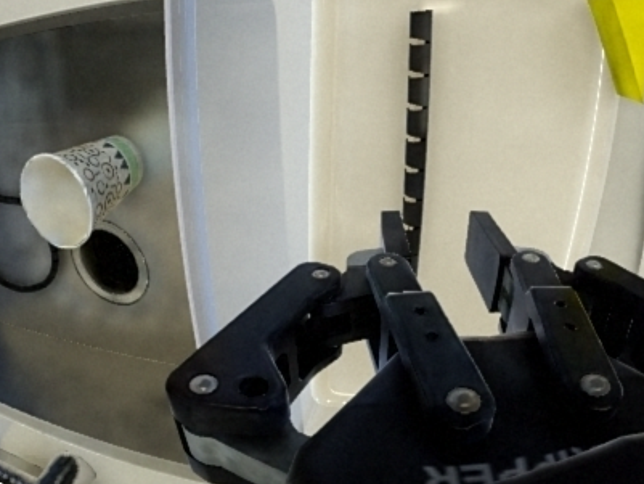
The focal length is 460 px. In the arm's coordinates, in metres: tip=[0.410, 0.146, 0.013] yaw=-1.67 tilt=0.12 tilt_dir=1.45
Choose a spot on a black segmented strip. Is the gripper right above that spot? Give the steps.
Black segmented strip: pixel (424, 24)
Going straight down, the gripper lands at: (425, 180)
Gap right in the picture ~ -0.004 m
Gap up in the picture ~ 0.077 m
Picture right, in the arm's axes = (cos(yaw), sin(yaw)) = (cos(-1.67), sin(-1.67)) = (-0.099, -0.995)
Picture up, in the arm's axes = (-sin(yaw), cos(yaw)) = (0.995, -0.099)
Move = gap right * picture right + gap up * picture up = -0.004 * (-0.099, -0.995) + 0.077 * (0.995, -0.099) = (0.077, -0.004) m
New position = tip + move = (0.410, 0.146) + (0.077, -0.004) = (0.487, 0.142) m
Distance to move = sqrt(0.077**2 + (-0.004)**2) = 0.077 m
Lined up (within 0.02 m)? 0.077 >= 0.02, so no
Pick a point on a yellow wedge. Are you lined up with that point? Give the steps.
Yellow wedge: pixel (627, 28)
Going straight down, the gripper lands at: (425, 180)
Gap right in the picture ~ 0.086 m
Gap up in the picture ~ 0.083 m
Picture right, in the arm's axes = (cos(yaw), sin(yaw)) = (cos(-1.67), sin(-1.67)) = (-0.099, -0.995)
Picture up, in the arm's axes = (-sin(yaw), cos(yaw)) = (0.995, -0.099)
Move = gap right * picture right + gap up * picture up = 0.086 * (-0.099, -0.995) + 0.083 * (0.995, -0.099) = (0.074, -0.094) m
New position = tip + move = (0.410, 0.146) + (0.074, -0.094) = (0.484, 0.052) m
Distance to move = sqrt(0.074**2 + (-0.094)**2) = 0.120 m
Lined up (within 0.02 m)? 0.120 >= 0.02, so no
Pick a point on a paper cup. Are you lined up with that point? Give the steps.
Paper cup: pixel (50, 192)
Going straight down, the gripper lands at: (425, 180)
Gap right in the picture ~ -0.339 m
Gap up in the picture ~ -0.059 m
Picture right, in the arm's axes = (cos(yaw), sin(yaw)) = (cos(-1.67), sin(-1.67)) = (-0.099, -0.995)
Picture up, in the arm's axes = (-sin(yaw), cos(yaw)) = (0.995, -0.099)
Move = gap right * picture right + gap up * picture up = -0.339 * (-0.099, -0.995) + (-0.059) * (0.995, -0.099) = (-0.025, 0.343) m
New position = tip + move = (0.410, 0.146) + (-0.025, 0.343) = (0.385, 0.489) m
Distance to move = sqrt((-0.025)**2 + 0.343**2) = 0.344 m
Lined up (within 0.02 m)? 0.344 >= 0.02, so no
